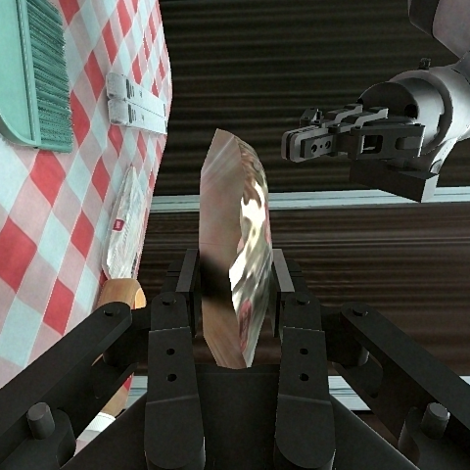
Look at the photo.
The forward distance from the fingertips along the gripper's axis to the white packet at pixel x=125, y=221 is 0.26 m.
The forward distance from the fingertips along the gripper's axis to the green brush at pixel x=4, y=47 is 0.13 m.
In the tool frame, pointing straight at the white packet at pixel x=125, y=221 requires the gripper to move down.
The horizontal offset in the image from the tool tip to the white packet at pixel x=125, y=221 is 0.13 m left.
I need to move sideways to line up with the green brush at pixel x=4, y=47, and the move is 0.15 m left.
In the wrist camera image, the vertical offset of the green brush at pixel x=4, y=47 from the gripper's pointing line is 0.10 m up.
